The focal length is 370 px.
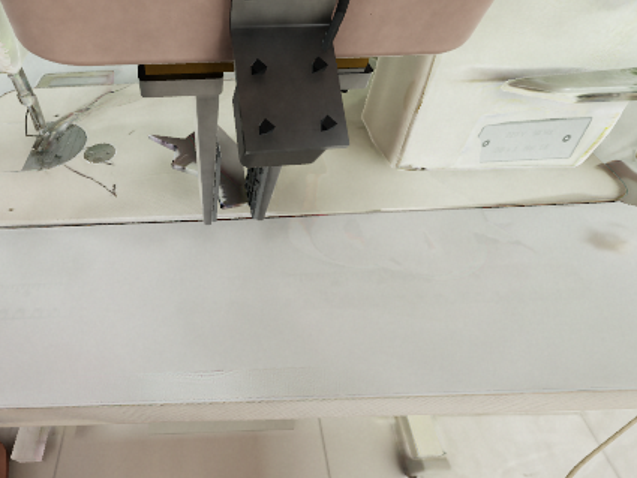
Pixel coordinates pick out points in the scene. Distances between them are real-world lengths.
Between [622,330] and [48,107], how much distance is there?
1.390 feet

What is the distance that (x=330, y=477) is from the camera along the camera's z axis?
32.50 inches

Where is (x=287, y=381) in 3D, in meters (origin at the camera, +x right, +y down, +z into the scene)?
(-0.019, 0.068, 0.180)

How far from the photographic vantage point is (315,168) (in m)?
0.281

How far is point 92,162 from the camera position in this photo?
9.76 inches

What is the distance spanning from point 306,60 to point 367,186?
0.590 ft

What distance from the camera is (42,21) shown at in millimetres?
78

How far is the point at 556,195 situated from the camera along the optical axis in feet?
0.977

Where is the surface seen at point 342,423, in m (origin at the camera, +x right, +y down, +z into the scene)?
(0.030, 0.424, 0.901)

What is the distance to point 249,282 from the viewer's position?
210 millimetres

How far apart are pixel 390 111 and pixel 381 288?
12.8cm

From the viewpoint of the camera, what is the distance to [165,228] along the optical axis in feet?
0.733

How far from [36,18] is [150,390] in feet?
0.503

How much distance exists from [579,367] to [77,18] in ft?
0.823

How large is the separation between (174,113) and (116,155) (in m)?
0.069

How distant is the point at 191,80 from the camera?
0.112m

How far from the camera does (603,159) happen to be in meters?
0.334

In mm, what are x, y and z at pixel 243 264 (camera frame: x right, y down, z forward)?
(-49, 15, 217)
